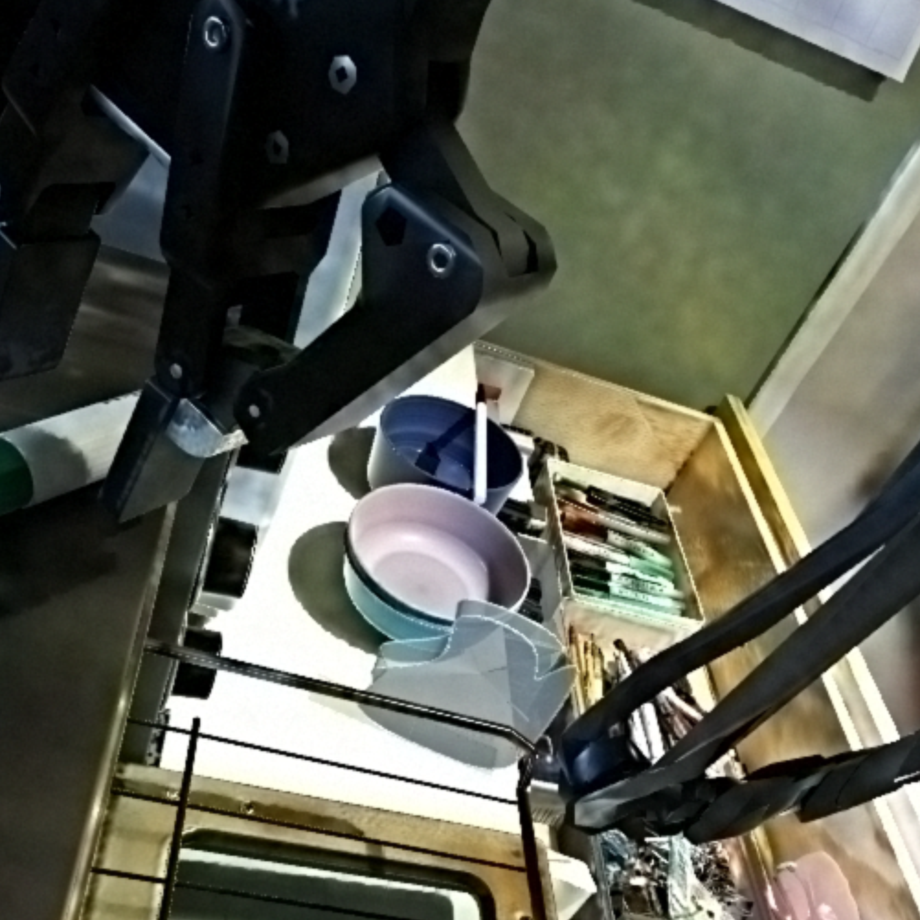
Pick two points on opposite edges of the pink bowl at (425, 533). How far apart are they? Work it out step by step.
Actual span ≈ 11.6 cm
Edge pixels: (351, 512), (523, 598)
Span in the image = √((523 − 351)² + (598 − 512)²) = 192 px
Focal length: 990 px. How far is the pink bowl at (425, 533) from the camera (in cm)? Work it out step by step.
Distance = focal length × actual span / span in the image = 990 × 11.6 / 192 = 59.8 cm
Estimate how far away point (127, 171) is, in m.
0.20
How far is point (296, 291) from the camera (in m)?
0.19
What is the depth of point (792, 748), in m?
0.88
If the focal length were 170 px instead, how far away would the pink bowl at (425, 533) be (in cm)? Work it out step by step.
Distance = focal length × actual span / span in the image = 170 × 11.6 / 192 = 10.3 cm
